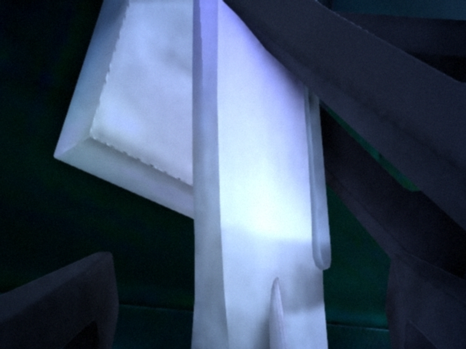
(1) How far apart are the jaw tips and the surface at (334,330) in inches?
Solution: 8.4 in
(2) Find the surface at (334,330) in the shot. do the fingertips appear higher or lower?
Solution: higher
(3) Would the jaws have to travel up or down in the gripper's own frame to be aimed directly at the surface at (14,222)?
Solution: down
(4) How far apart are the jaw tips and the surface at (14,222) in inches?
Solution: 5.4 in
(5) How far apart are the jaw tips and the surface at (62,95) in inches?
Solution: 6.4 in
